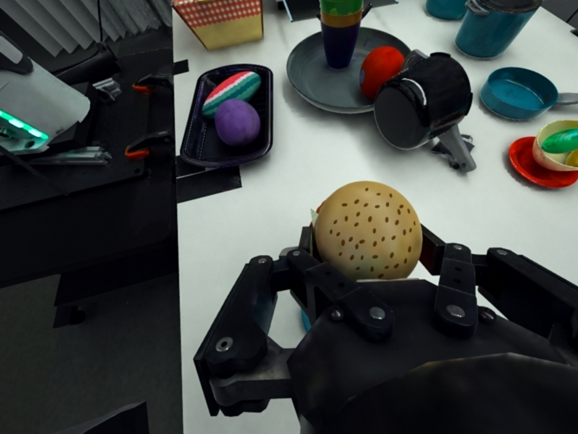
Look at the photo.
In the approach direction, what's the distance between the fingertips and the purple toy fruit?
18.8 centimetres
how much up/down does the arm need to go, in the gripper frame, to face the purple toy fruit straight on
up 9.1 centimetres
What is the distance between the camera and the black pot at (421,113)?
26.9 centimetres
